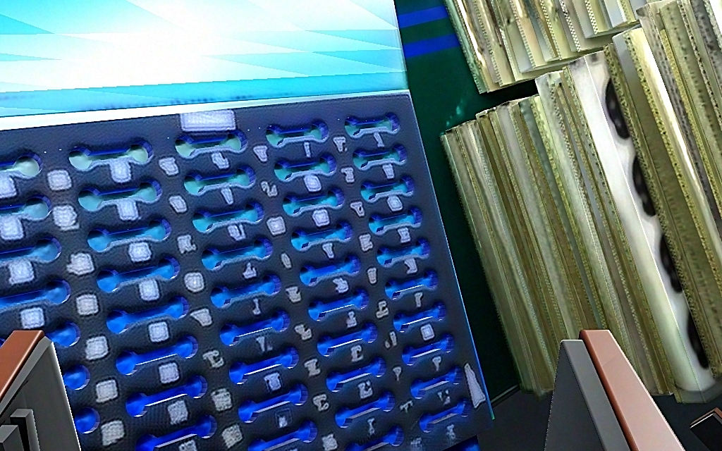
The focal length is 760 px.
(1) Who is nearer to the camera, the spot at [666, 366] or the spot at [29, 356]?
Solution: spot at [29, 356]
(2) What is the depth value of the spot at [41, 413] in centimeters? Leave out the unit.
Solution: 10.5
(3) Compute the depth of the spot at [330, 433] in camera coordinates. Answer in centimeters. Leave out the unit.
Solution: 45.5
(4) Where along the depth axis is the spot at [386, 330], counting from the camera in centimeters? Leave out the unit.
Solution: 49.1
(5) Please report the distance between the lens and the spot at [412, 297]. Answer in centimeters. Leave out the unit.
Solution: 50.8
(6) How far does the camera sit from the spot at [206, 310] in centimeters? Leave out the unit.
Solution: 42.8
